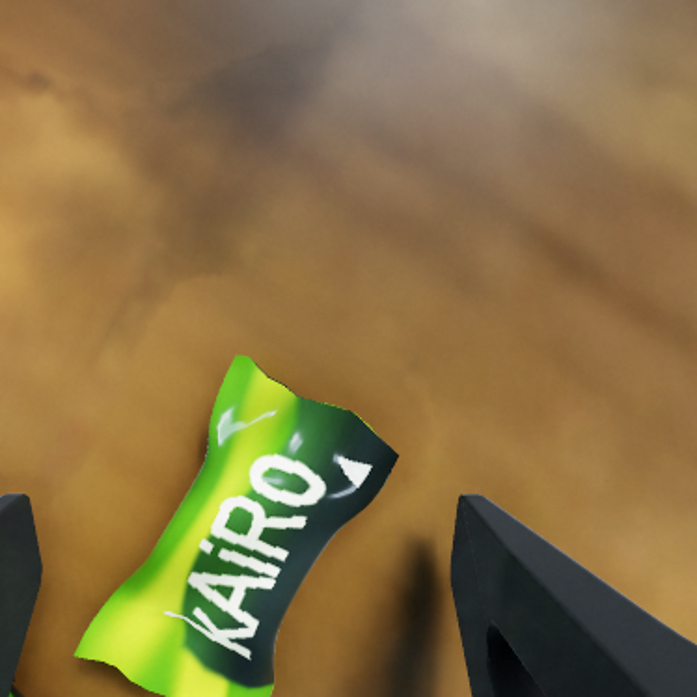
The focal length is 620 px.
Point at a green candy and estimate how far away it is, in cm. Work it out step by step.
Position in the image: (259, 470)
Endpoints: (163, 694), (317, 402)
Apparent size = √((317 - 163)² + (694 - 402)²) = 330 px
True size ≈ 4.3 cm
Distance = focal length × true size / apparent size = 620 × 4.3 / 330 = 8.1 cm
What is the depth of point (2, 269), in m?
0.094
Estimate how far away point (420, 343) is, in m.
0.093
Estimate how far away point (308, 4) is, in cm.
9.8
